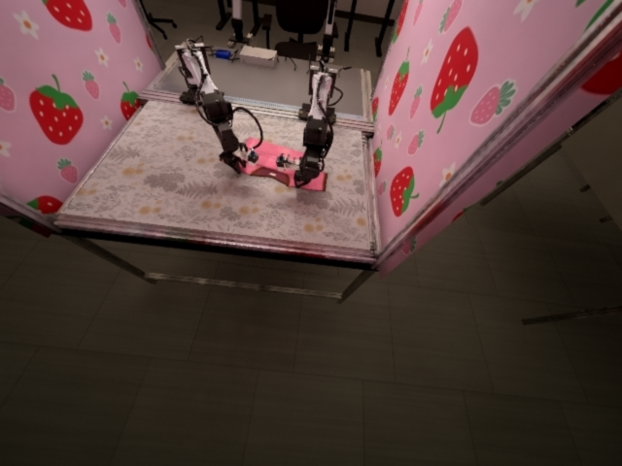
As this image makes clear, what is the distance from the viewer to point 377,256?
0.81m

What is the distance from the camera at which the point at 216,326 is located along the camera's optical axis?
1323 mm

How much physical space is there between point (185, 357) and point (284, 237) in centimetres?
101.3

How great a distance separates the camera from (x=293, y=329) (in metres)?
1.36

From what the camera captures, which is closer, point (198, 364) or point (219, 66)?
point (198, 364)

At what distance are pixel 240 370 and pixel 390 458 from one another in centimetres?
89.2

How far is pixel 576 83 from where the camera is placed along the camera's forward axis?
266 millimetres

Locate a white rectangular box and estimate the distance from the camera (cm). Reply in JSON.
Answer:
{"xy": [261, 55], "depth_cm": 134.4}

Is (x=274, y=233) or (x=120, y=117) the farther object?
(x=120, y=117)

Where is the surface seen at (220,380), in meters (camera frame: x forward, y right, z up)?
(1.199, -0.499, -0.808)

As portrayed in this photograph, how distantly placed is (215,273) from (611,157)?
7.813 feet

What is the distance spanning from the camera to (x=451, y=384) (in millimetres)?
1298

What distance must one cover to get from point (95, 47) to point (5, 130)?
49.9cm

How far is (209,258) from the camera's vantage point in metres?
1.52

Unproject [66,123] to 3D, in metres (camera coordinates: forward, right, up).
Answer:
(0.809, -0.905, 0.405)

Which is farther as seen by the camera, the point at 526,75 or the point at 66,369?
the point at 66,369

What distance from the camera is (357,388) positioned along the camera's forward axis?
4.074 feet

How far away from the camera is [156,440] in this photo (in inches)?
41.73
